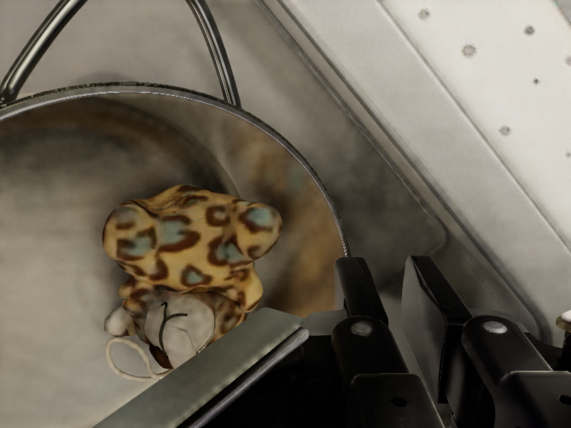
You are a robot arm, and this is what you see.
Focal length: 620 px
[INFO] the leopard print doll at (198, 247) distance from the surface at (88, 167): 42 millimetres
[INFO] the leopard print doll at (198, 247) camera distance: 179 millimetres
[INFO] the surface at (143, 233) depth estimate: 173 millimetres
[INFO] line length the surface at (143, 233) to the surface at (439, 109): 88 millimetres
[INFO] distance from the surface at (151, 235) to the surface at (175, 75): 55 millimetres
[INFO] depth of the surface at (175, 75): 198 millimetres
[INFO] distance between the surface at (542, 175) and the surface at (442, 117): 26 millimetres
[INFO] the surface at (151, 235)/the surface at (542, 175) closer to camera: the surface at (542, 175)
